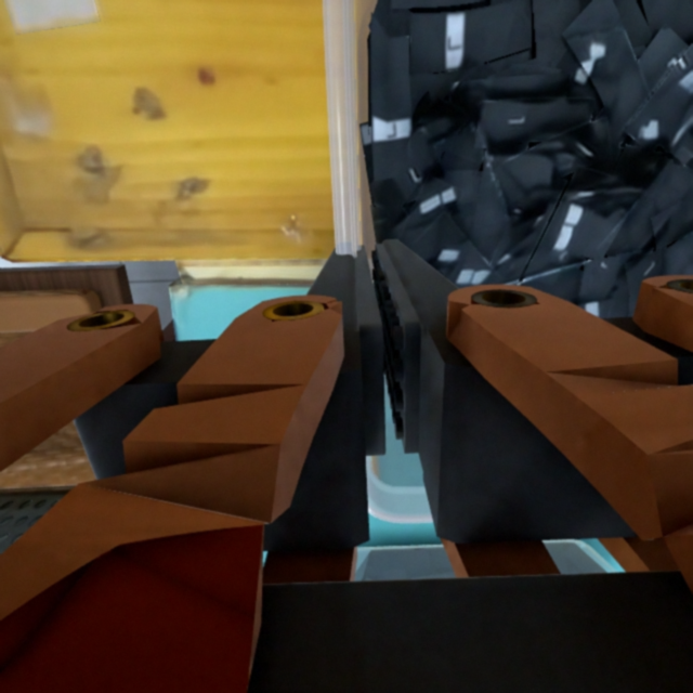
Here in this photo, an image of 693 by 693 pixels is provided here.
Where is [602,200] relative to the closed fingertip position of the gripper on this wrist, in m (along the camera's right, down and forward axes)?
(0.068, -0.025, 0.006)

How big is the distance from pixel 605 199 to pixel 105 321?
5.14 inches

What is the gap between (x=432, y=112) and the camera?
106 millimetres

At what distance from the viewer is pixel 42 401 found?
27mm

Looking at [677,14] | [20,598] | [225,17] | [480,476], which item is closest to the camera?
[20,598]

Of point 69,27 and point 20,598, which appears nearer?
point 20,598

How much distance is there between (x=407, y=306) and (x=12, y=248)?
0.16 meters

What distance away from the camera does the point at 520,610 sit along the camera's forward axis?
0.02m

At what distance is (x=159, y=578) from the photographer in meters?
0.02

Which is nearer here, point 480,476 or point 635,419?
point 635,419

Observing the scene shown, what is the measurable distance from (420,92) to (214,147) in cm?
7.3

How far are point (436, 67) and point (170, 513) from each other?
12.5cm

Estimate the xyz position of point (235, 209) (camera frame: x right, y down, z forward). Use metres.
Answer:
(-0.041, -0.051, 0.147)

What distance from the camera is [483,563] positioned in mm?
42

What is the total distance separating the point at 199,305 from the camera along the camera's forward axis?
0.16 meters

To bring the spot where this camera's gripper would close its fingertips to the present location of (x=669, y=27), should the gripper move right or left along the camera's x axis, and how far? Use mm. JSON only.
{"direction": "right", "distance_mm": 77}

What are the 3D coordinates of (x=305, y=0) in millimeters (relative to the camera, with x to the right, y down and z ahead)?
(-13, -110, 125)

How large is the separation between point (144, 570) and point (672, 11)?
0.16m

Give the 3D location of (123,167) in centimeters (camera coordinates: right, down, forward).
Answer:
(-7.8, -6.2, 13.8)

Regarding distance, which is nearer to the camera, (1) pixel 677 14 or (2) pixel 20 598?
(2) pixel 20 598

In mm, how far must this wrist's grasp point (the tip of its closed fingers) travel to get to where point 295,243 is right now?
57

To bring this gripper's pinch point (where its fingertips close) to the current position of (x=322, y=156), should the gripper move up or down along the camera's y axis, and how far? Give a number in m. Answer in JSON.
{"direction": "up", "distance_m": 0.051}

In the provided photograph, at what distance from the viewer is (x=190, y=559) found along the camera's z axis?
0.056ft

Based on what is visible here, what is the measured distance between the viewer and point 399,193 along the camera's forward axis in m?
0.11

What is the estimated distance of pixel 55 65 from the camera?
12.5cm

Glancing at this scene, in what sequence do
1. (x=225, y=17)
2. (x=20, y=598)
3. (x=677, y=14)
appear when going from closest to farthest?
(x=20, y=598) < (x=677, y=14) < (x=225, y=17)

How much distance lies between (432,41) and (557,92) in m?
0.04
